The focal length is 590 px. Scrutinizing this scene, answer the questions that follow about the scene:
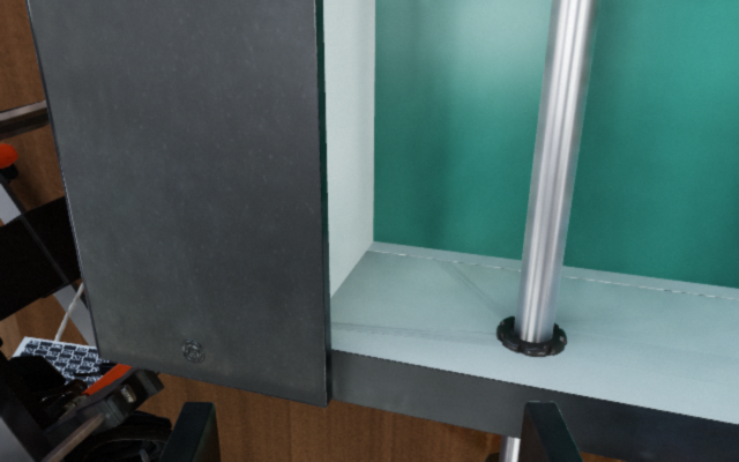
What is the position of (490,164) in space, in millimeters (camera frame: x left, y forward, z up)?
(-62, 305, 34)

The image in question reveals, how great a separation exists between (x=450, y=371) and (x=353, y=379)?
4.2 centimetres

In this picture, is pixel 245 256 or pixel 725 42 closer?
pixel 245 256

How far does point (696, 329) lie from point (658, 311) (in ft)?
0.060

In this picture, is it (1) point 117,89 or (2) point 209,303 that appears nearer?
(1) point 117,89

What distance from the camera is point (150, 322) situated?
10.17 inches

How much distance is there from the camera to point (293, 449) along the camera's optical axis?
4.797ft

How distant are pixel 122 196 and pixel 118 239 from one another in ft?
0.067

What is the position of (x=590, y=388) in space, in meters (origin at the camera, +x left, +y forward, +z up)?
(-0.082, 0.219, -0.058)

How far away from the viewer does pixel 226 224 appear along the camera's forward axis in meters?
0.227

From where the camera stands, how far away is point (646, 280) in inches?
11.77

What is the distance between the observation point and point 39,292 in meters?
0.498

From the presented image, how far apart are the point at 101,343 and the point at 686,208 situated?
0.284 meters

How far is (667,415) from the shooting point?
8.21 inches

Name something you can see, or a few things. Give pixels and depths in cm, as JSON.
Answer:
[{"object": "foosball rod", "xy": [565, 30], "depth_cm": 19.7}]

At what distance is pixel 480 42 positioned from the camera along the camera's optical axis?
285 mm

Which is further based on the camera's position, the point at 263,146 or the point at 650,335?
the point at 650,335

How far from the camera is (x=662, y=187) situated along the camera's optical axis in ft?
0.933
